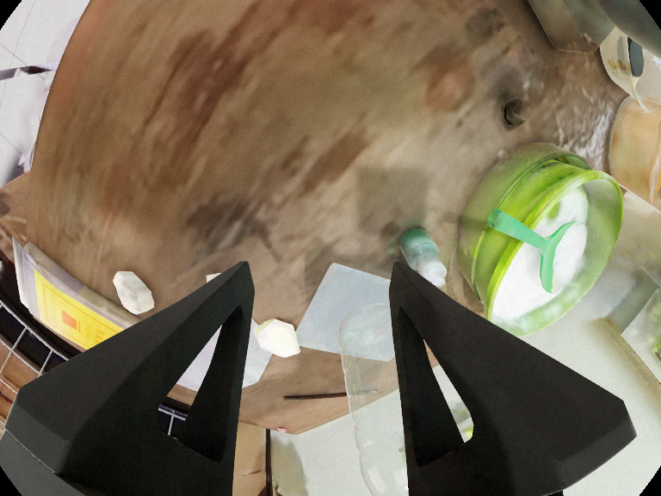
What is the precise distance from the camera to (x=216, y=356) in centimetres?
7.2

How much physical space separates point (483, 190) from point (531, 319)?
14.2 centimetres

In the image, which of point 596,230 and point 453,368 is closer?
point 453,368

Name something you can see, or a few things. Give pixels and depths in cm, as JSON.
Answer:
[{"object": "green spoon", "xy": [564, 253], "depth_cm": 17.7}, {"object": "flat sheet", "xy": [338, 282], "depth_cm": 21.2}, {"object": "small green dropper bottle", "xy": [416, 244], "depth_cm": 18.1}]

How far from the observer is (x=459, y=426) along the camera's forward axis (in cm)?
23.1

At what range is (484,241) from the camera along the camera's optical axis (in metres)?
0.170

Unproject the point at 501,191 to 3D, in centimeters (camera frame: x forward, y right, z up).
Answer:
(15.6, 11.5, 3.8)

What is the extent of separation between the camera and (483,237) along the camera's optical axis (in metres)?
0.170

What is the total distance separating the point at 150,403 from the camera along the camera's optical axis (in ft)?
0.107

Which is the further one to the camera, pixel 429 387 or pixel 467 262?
pixel 467 262

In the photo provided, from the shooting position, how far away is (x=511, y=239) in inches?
5.44

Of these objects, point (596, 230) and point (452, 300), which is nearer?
point (452, 300)

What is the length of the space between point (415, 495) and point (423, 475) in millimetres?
12

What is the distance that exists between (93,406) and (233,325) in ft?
0.184

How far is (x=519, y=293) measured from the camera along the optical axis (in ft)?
0.628

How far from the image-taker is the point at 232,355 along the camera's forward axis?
73 millimetres

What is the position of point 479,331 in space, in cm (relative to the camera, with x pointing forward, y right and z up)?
(4.3, 2.7, -1.5)
